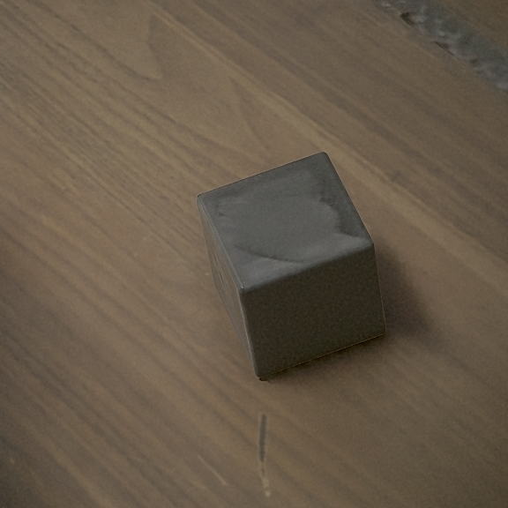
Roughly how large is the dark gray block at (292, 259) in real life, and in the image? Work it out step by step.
Physical span ≈ 7.4 cm
Opposite edges: (261, 173), (326, 354)
Span in the image = √((326 − 261)² + (354 − 173)²) = 192 px
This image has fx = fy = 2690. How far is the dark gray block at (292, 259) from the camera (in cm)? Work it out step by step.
Depth = focal length × physical span / span in the image = 2690 × 7.4 / 192 = 103.7 cm
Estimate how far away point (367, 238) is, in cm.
99.9
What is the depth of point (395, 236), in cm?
107.0
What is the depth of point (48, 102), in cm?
114.9
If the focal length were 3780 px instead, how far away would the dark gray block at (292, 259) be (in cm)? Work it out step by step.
Depth = focal length × physical span / span in the image = 3780 × 7.4 / 192 = 145.7 cm
